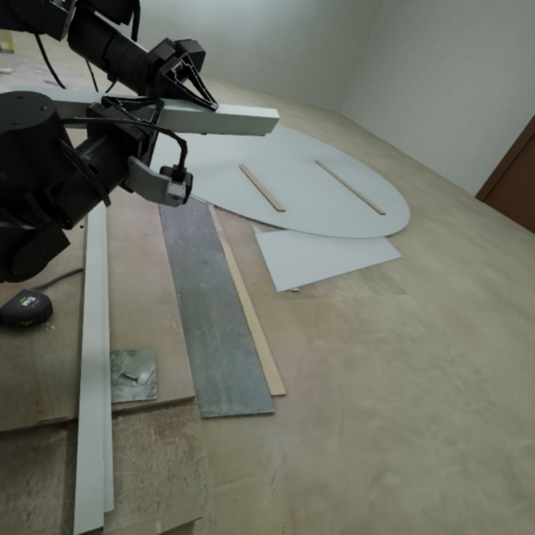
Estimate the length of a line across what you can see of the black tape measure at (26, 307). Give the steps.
Actual size ≈ 7.1 cm
Endpoints: (26, 289), (26, 327)
Apparent size = 327 - 289 = 38 px
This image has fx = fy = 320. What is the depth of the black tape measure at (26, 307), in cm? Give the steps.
Distance from the camera = focal length * actual size / apparent size = 320 * 7.1 / 38 = 59.8 cm
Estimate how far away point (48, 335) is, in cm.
57.2
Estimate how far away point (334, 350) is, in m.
0.819
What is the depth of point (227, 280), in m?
0.899
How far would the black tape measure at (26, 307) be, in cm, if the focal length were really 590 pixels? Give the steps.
Distance from the camera = focal length * actual size / apparent size = 590 * 7.1 / 38 = 110.2 cm
